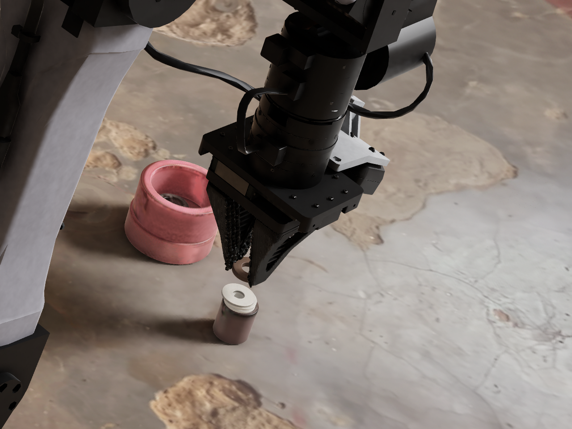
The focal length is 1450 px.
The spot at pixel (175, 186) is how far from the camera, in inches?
45.6 in.
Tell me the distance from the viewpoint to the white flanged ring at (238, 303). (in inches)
41.4 in.
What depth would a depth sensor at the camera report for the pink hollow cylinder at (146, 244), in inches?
44.1 in.
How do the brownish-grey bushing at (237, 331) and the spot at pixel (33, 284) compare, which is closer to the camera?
The spot at pixel (33, 284).
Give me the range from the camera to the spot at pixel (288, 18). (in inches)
36.8 in.
